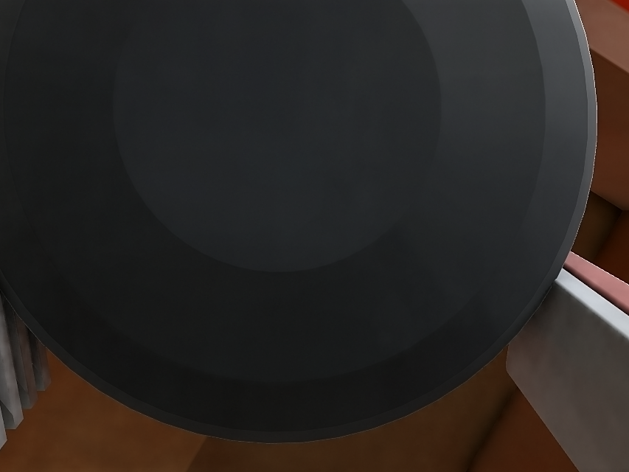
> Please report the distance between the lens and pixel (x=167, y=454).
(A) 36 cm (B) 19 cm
B
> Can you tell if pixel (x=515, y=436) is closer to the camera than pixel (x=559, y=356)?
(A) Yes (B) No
B
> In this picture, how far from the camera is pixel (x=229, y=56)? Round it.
5 cm.
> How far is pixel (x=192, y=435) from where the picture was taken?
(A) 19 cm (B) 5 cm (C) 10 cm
A
